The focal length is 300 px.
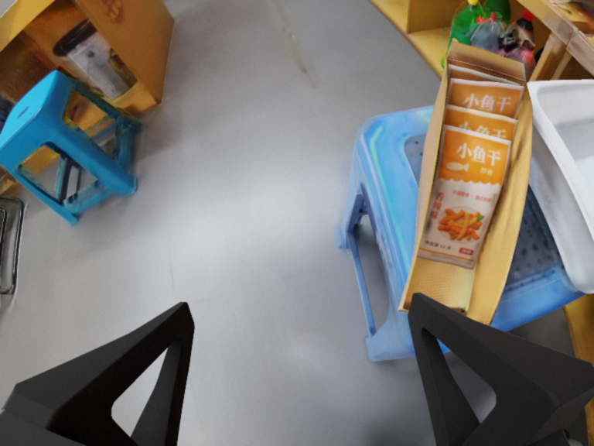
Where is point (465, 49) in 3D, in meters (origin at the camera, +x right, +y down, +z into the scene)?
(0.133, -0.137, 0.184)

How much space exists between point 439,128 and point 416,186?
0.105 metres

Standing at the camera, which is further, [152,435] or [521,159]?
[521,159]

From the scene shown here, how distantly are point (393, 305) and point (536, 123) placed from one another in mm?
229

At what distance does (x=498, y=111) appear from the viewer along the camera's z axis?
0.627 feet

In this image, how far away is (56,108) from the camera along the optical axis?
2.136 ft

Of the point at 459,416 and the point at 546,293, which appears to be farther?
the point at 546,293

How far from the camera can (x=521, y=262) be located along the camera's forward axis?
0.238 m

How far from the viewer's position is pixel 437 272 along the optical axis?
0.835ft

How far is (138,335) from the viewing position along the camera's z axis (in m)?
0.077

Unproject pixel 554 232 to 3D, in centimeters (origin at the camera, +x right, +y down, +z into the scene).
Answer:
(25.0, 0.9, 21.8)

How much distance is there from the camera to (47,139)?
660mm

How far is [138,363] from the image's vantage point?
7.1cm

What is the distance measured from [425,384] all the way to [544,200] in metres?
0.247

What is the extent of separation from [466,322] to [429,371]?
28 millimetres

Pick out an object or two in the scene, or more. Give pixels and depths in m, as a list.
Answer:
- orange snack packet (507, 98): 0.182 m
- bright blue stool (19, 138): 0.611 m

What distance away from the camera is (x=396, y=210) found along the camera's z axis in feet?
0.936

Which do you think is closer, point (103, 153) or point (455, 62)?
point (455, 62)
